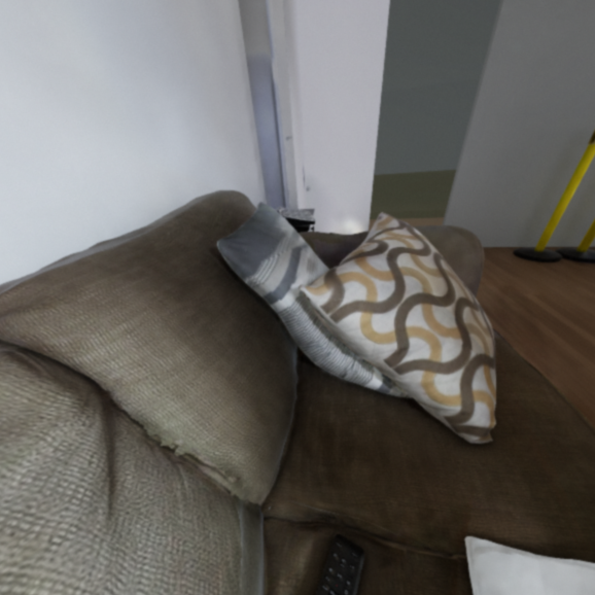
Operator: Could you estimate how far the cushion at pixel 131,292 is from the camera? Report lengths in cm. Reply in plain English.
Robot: 28.8 centimeters, roughly.
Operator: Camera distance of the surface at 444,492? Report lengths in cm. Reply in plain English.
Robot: It's about 36.6 centimeters away.
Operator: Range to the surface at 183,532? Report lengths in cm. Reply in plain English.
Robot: Close to 22.3 centimeters.
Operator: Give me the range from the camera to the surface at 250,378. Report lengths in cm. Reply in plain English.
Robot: Looks like 36.5 centimeters.
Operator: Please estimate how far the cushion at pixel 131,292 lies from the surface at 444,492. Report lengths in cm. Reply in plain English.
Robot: Best guess: 56.0 centimeters.
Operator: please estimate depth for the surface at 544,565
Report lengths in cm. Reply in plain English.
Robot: It's roughly 28.7 centimeters from the lens.
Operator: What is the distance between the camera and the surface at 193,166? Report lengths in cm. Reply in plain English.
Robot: 90.5 centimeters, roughly.
